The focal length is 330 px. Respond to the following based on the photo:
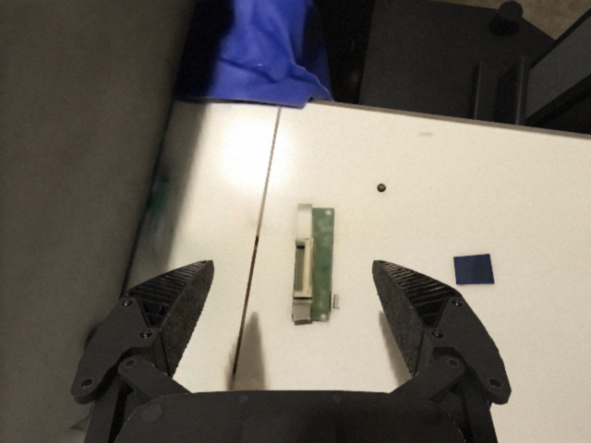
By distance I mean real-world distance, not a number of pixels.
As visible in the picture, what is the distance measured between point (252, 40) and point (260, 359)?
0.925 feet

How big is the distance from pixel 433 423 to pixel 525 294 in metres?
0.240

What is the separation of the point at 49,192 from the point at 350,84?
1048 millimetres

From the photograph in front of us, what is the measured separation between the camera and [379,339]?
0.262 meters

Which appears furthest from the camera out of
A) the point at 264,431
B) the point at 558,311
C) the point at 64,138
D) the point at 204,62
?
the point at 204,62

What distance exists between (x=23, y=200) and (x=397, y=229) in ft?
0.819

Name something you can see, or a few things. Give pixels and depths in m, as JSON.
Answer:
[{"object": "small green circuit board", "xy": [319, 256], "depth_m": 0.270}]

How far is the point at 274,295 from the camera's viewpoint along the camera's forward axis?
27.0 centimetres

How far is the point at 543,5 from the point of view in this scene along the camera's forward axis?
1.099m

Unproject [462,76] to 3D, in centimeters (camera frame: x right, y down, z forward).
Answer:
(39.3, -34.3, 77.2)

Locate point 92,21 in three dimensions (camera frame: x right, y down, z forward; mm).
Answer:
(-119, -118, 193)

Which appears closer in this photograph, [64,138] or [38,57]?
[38,57]

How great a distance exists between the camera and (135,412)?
80 millimetres

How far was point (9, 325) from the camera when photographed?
174mm

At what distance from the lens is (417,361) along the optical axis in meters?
0.132

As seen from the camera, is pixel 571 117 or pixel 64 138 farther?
pixel 571 117

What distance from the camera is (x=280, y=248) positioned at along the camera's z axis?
275 mm

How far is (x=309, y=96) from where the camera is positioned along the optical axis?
29.3cm
